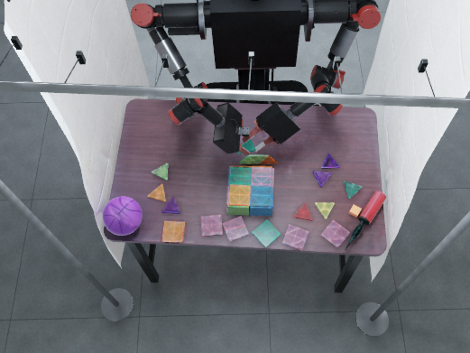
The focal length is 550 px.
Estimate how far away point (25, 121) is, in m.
3.06
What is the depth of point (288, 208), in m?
1.99
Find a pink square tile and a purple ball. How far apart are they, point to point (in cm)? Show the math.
Pink square tile: at (291, 234), depth ≈ 193.3 cm
Purple ball: at (124, 211), depth ≈ 185.3 cm
Gap in the image plane ≈ 58.4 cm
Depth gap = 193.3 − 185.3 = 8.0 cm
Distance = √(gap in the image plane² + depth gap²) = √(58.4² + 8.0²) = 58.9 cm
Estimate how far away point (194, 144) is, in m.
2.12
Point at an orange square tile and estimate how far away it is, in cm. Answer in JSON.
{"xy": [170, 231], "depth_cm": 194.8}
